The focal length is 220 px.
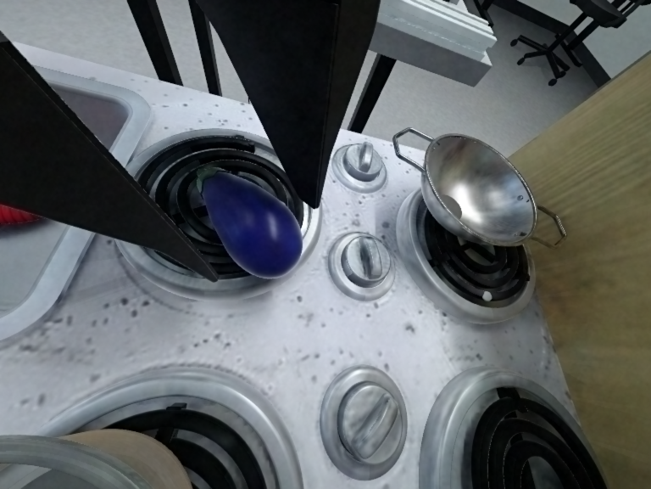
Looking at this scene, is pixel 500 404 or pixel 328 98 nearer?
pixel 328 98

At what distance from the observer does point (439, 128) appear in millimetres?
1347

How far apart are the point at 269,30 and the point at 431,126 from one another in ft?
5.177

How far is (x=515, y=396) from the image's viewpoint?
0.464 ft

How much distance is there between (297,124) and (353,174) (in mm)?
117

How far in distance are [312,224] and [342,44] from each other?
0.105 metres

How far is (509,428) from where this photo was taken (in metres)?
0.132

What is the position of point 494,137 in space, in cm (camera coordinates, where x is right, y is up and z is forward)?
(114.9, 72.8, 147.6)

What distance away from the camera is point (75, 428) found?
0.092 m

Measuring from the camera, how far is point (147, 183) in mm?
133

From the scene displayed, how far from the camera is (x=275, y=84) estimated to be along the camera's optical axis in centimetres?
8.0

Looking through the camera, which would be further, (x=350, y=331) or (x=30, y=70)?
(x=350, y=331)

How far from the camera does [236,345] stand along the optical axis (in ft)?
0.419

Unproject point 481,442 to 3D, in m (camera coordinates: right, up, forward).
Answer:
(0.090, -0.114, 0.125)

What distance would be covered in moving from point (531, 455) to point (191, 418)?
19.0 centimetres

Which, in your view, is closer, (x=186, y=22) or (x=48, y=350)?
(x=48, y=350)

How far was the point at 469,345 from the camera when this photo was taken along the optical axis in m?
0.166
